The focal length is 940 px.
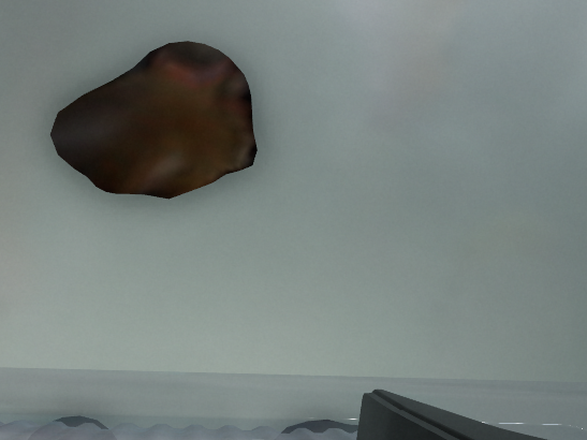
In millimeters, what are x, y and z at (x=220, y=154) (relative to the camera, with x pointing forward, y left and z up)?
(175, 14, 12)

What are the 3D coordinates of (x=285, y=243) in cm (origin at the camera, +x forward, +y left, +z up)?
(18.9, 0.2, -0.5)

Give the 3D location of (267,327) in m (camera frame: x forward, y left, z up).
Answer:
(0.193, 0.005, -0.022)

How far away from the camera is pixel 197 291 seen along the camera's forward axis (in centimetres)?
19.0

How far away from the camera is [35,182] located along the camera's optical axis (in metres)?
0.182

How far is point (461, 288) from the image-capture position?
0.194 m

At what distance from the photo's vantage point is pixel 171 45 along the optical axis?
6.95 inches

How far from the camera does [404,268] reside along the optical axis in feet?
0.630

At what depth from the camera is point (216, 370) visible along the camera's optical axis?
0.194m

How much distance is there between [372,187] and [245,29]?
4.0cm

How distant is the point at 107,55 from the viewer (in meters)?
0.177

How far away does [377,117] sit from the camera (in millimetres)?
184

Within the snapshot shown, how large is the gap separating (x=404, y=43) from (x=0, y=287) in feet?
0.304

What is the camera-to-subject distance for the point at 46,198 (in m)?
0.183

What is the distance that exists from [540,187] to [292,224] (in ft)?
0.161

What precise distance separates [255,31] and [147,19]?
0.81 inches

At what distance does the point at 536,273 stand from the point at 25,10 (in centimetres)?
11.3
